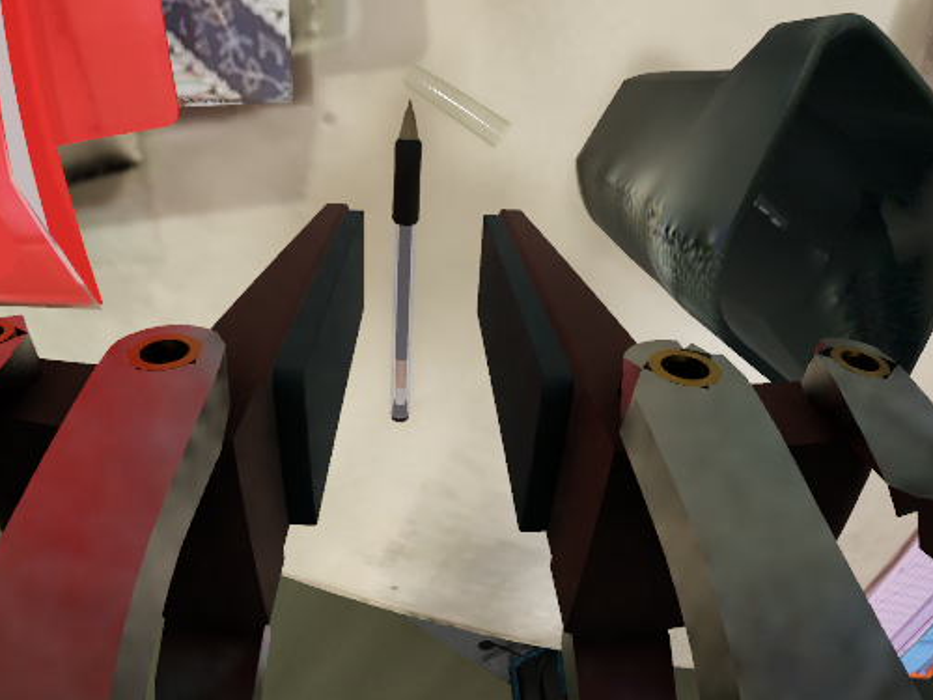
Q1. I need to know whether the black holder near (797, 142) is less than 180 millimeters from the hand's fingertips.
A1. yes

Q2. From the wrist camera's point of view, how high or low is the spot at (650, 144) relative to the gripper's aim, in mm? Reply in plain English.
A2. The up/down offset of the spot at (650, 144) from the tool axis, in the tool frame, is 13 millimeters up.

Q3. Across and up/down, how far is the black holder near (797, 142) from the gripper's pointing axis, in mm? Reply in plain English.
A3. In the gripper's frame, pointing the fingers straight at the black holder near (797, 142) calls for a shift of 112 millimeters right and 19 millimeters up.

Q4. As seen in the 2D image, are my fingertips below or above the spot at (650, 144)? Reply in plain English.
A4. In the 2D image, the fingertips are below the spot at (650, 144).

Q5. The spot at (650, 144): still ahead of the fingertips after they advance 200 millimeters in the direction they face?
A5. no

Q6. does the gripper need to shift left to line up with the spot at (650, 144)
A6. no

